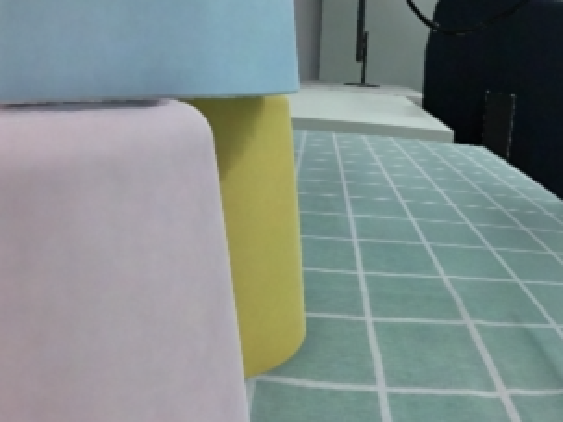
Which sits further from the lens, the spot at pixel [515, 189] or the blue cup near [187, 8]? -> spot at pixel [515, 189]
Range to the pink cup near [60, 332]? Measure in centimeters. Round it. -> 6
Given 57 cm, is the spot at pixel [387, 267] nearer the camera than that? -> Yes
